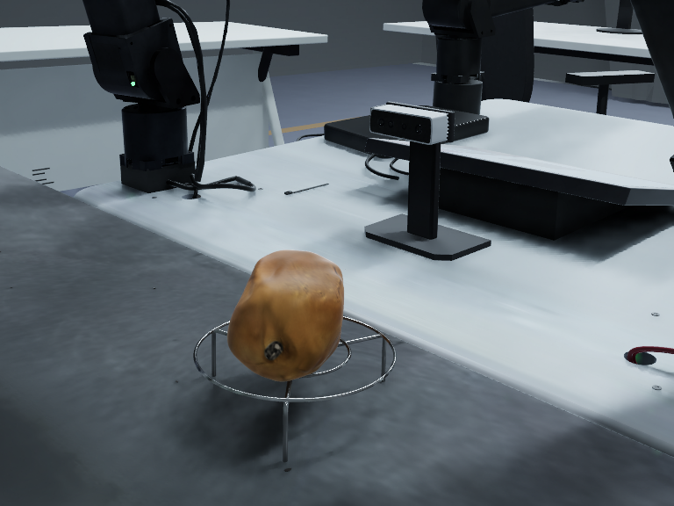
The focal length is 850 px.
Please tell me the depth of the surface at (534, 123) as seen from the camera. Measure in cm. approx. 114.8 cm
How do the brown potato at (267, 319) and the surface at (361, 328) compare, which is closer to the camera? the brown potato at (267, 319)
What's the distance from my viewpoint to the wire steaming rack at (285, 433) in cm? approx. 41.1 cm
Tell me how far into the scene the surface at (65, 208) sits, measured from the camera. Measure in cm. approx. 81.2 cm
